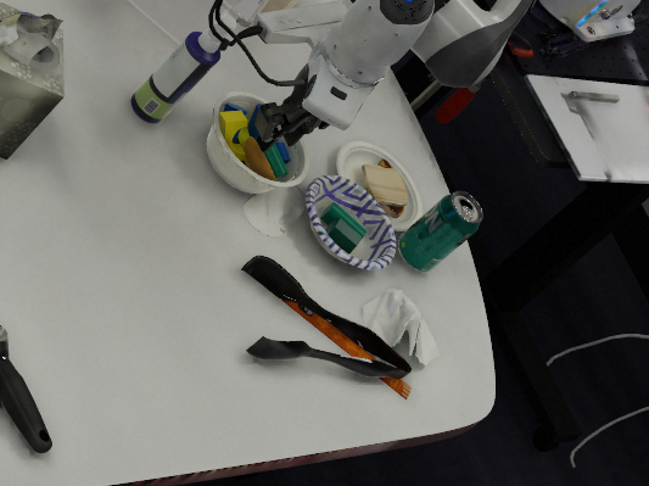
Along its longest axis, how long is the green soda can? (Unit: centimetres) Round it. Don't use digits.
thirteen centimetres
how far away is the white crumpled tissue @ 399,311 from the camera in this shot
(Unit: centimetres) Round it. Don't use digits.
three hundred twenty-two centimetres
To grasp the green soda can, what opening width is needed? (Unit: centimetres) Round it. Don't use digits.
six centimetres
